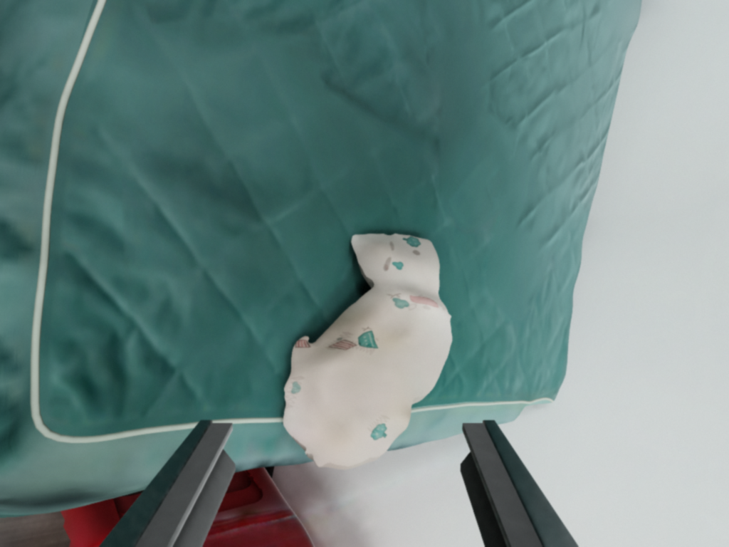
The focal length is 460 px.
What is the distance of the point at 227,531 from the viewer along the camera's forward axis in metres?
0.74

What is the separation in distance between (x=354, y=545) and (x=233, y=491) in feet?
0.80

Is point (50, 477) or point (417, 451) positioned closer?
point (50, 477)

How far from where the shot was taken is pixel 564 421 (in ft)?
1.99

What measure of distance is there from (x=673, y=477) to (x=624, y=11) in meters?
0.54

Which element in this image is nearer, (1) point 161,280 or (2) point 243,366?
(1) point 161,280

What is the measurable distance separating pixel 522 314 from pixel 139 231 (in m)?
0.39

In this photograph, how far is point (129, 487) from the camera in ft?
0.94

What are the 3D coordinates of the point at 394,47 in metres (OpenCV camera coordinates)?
(0.021, -0.161, 0.329)

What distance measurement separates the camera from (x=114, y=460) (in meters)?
0.25

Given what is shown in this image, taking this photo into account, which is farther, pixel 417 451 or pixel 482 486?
pixel 417 451

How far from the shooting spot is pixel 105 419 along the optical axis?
23.8 centimetres

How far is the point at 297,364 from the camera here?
30.2cm

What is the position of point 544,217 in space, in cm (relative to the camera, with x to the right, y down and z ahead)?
(19.5, -6.1, 50.0)

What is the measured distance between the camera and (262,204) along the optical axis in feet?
0.93

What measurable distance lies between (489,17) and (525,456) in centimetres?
54.5

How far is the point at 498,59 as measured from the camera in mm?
407
